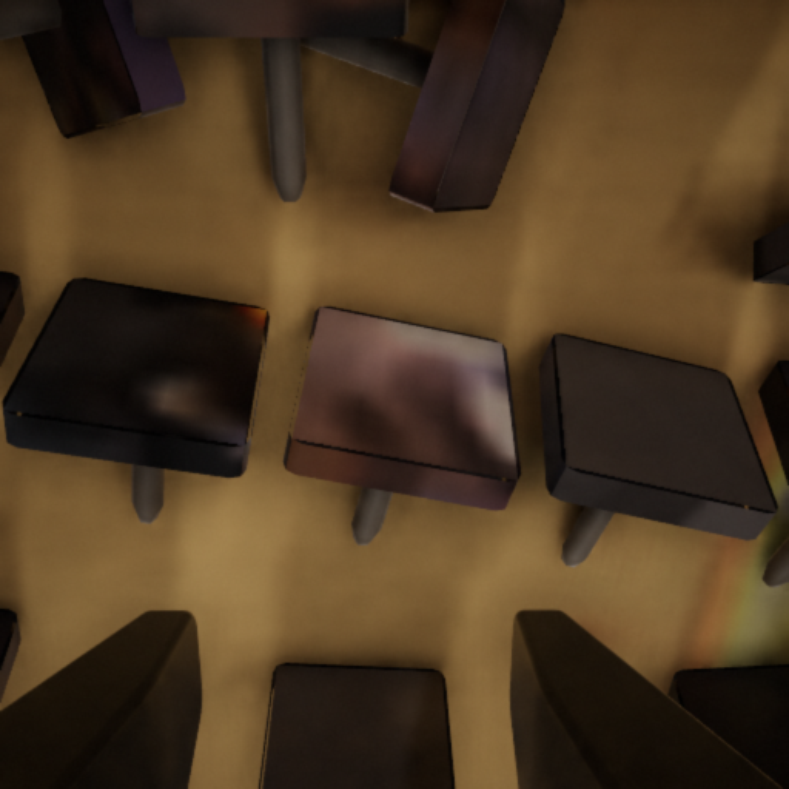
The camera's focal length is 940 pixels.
The off-center distance of point (367,188) from the gripper centerline is 0.1 centimeters right.
The planar move that aligns the end effector with point (247,666) is 1.2 centimeters left and 0.8 centimeters down.
The end effector points straight at point (70,144) after shifting 2.4 centimeters left and 4.4 centimeters up.
